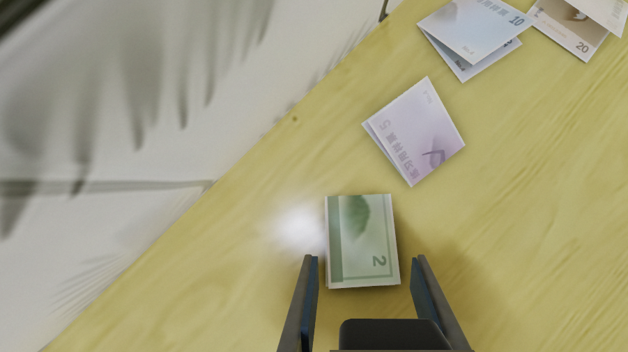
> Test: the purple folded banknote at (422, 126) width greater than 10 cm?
No
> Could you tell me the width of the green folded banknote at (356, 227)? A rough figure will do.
5 cm
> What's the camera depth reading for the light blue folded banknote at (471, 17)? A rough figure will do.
24 cm
